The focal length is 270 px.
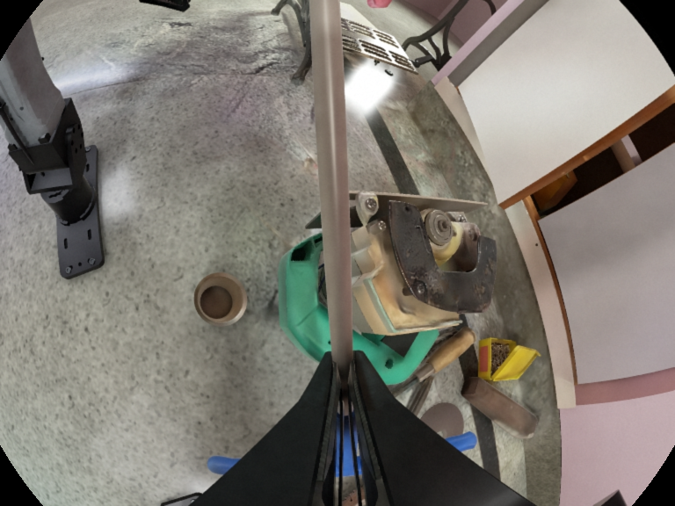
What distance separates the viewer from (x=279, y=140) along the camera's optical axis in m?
0.420

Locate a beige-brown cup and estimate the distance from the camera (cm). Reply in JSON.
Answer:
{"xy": [214, 305], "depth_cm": 29.3}

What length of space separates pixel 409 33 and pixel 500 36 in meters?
0.936

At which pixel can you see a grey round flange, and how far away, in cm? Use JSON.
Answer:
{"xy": [433, 227], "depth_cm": 20.9}

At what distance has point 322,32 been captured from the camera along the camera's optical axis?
0.043 meters

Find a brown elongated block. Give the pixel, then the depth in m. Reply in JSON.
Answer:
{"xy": [499, 407], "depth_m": 0.376}

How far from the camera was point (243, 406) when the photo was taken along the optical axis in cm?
26.8

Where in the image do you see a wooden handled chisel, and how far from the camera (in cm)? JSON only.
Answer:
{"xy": [453, 345], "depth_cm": 36.4}

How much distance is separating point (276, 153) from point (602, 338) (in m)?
0.672

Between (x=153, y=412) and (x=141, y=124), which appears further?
(x=141, y=124)

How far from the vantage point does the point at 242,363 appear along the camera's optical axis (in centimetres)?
28.7

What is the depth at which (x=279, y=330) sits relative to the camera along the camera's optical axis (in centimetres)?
32.0

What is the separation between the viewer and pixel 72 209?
0.681 feet

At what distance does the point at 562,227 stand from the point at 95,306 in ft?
2.358

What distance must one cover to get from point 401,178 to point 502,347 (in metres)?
0.413

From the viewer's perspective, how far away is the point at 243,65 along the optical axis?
1.477ft

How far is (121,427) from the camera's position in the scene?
191 millimetres

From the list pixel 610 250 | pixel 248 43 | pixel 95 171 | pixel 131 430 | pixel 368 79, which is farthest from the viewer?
pixel 368 79

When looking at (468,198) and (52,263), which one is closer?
(52,263)

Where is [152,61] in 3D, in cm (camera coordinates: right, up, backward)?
(-38.3, 39.6, -35.9)

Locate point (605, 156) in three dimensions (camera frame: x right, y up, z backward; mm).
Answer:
(806, 290, -477)
